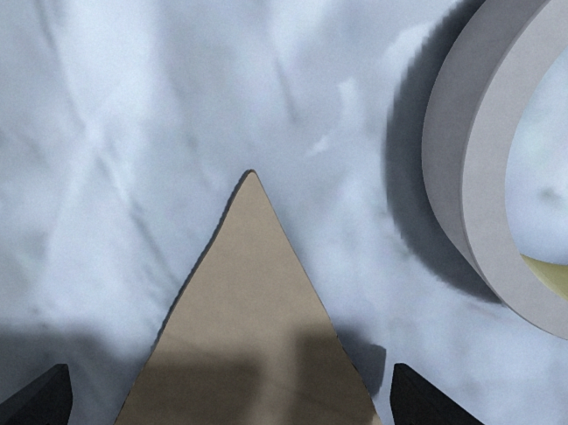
(1) fingertips to the point at x=195, y=271, forward component along the tool axis only?
Solution: 0.5 centimeters
(2) lateral offset of the point at x=195, y=271 from the gripper fingers?
Solution: 0.9 centimeters left
